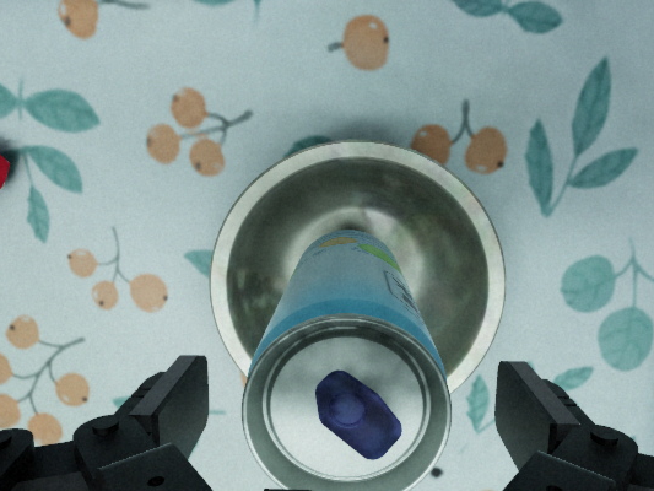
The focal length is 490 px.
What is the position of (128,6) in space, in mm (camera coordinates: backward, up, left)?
(-250, 120, 100)

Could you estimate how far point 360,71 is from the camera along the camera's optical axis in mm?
251

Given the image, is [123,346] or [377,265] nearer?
[377,265]

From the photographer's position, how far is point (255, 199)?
0.722 feet

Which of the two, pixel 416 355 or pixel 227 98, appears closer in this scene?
pixel 416 355

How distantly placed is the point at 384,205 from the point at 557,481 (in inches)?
7.55

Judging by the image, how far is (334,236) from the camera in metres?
0.24

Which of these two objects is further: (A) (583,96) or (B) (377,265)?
(A) (583,96)

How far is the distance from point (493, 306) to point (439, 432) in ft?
0.36

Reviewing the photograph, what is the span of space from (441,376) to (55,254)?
23.6 cm

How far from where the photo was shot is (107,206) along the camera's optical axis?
26.9cm

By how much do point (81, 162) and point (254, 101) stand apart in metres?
0.10

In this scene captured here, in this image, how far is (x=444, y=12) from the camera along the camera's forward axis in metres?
0.24

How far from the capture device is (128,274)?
27.6 centimetres

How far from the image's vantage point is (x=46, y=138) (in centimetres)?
26.4

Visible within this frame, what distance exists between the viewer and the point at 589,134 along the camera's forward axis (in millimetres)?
251

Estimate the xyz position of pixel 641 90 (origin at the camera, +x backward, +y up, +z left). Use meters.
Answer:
(-0.247, 0.079, -0.160)

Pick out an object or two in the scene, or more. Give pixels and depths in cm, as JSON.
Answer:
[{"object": "light blue drink can", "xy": [340, 427], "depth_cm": 13.0}]
